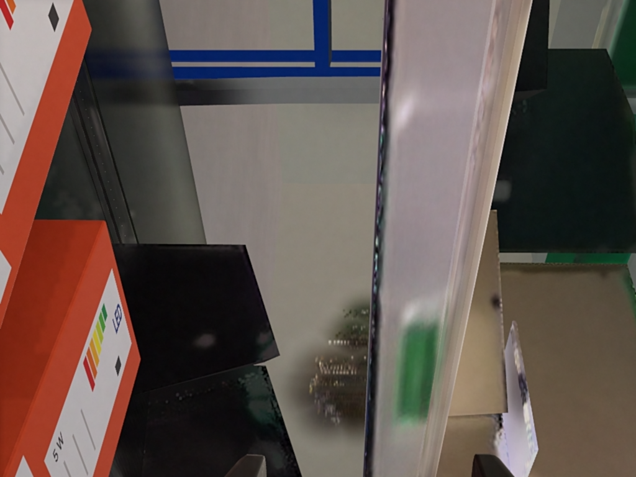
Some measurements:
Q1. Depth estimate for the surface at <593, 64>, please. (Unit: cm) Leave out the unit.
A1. 119

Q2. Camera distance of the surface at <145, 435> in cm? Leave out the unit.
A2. 135

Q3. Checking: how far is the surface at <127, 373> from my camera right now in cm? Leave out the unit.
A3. 37

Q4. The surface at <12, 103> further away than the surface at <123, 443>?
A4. No.

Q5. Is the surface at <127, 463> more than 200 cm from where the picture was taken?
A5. No.

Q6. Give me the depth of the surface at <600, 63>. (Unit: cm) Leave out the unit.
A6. 119

